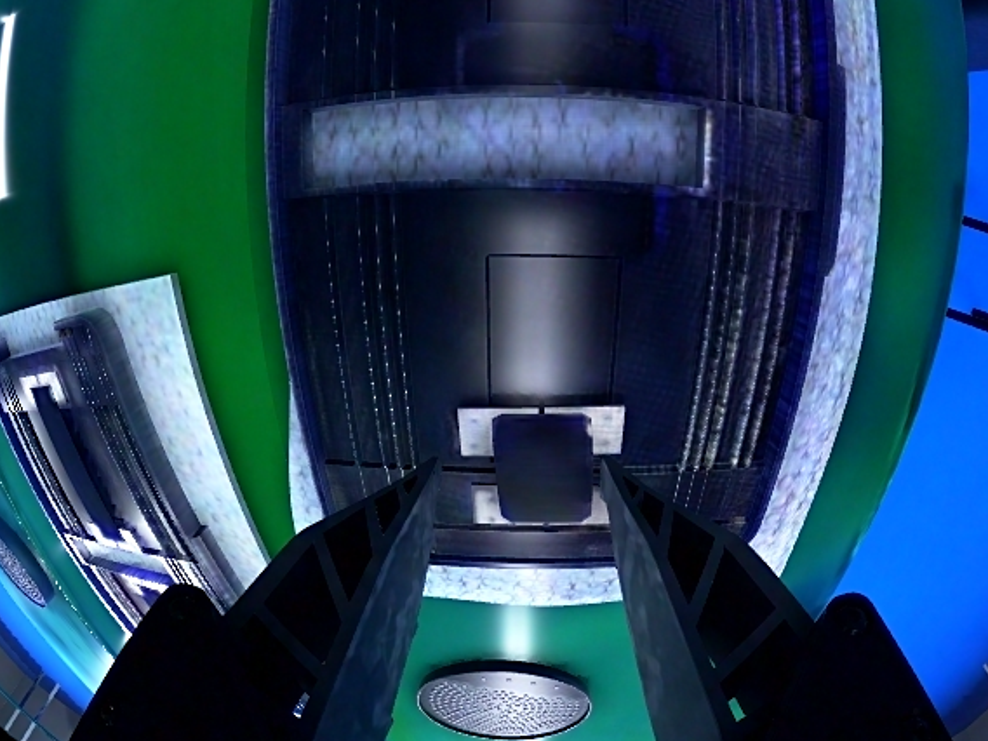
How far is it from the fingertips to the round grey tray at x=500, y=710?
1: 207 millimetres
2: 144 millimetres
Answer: 1
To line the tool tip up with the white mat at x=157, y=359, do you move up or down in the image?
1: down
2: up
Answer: 2
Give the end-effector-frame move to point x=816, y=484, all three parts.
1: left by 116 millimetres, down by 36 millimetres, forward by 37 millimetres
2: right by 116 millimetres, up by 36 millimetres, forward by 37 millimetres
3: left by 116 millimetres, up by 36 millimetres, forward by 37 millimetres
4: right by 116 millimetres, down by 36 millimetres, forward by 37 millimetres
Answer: 4
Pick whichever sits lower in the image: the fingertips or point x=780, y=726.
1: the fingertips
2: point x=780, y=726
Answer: 2
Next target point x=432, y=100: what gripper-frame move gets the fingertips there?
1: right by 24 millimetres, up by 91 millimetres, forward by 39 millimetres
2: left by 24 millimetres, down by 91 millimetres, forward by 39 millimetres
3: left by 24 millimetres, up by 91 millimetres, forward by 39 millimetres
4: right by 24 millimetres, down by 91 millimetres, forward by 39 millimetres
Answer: 3
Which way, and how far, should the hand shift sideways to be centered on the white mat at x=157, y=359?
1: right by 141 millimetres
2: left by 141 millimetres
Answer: 2
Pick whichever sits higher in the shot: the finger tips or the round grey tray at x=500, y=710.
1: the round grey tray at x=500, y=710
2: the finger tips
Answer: 2
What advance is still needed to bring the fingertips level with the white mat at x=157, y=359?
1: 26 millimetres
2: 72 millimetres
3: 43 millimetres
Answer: 3
